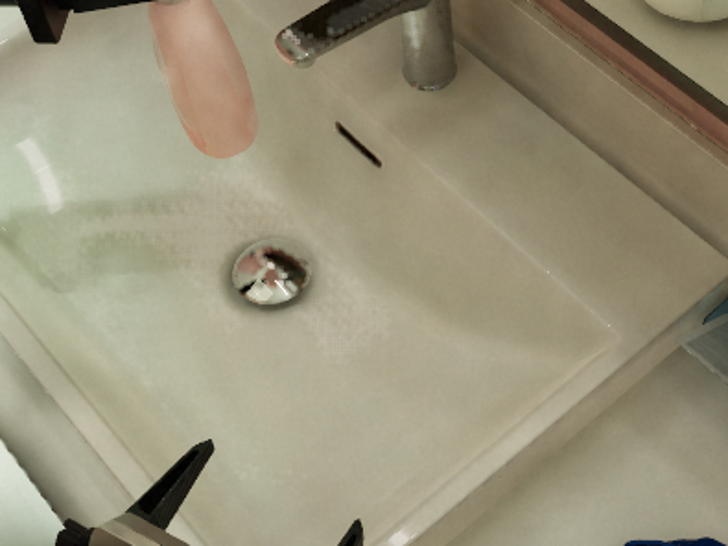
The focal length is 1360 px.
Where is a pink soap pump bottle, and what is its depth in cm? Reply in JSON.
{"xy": [199, 61], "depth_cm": 93.6}
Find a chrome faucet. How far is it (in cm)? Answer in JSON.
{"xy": [434, 65], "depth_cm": 108.1}
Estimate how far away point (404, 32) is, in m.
1.061
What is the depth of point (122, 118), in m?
1.208
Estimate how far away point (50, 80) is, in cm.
119.0
